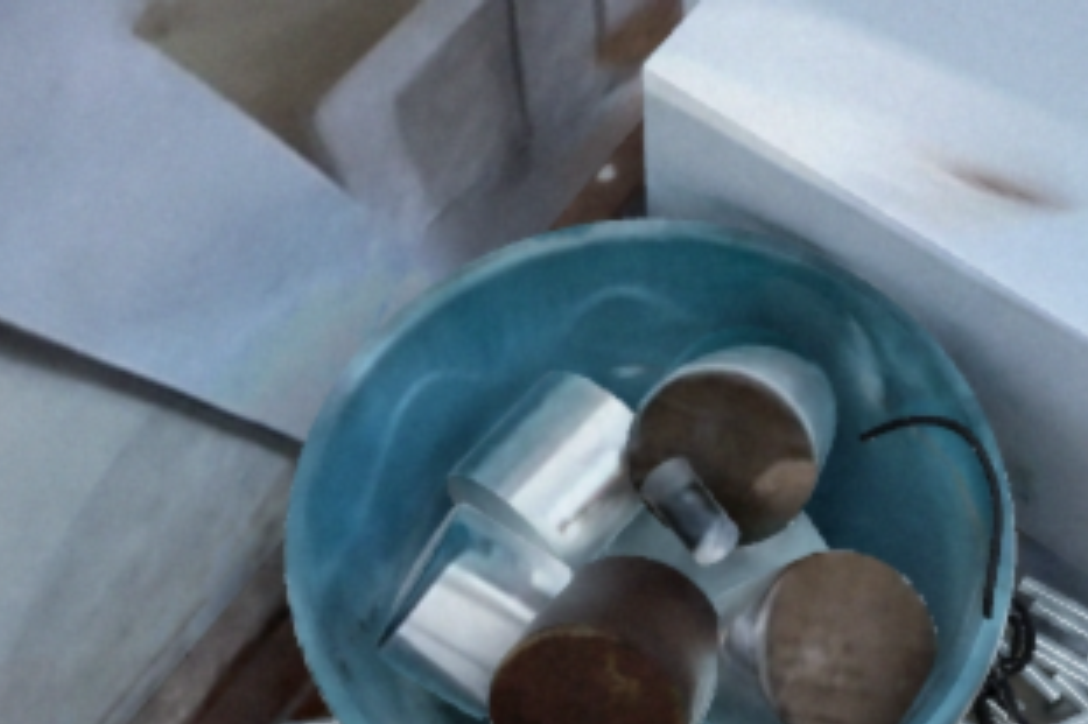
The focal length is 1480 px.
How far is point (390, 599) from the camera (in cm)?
36.3
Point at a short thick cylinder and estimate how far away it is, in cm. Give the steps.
Location: (855, 617)
Endpoints: (717, 659), (933, 659)
Size in pixels = 933 − 717 = 216 px
Physical size ≈ 4.9 cm
Depth = focal length × physical size ÷ size in pixels = 1480 × 4.9 ÷ 216 = 33.6 cm
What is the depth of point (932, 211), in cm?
34.4
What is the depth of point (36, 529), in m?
0.36
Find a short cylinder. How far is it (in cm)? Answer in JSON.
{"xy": [610, 655], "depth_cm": 32.0}
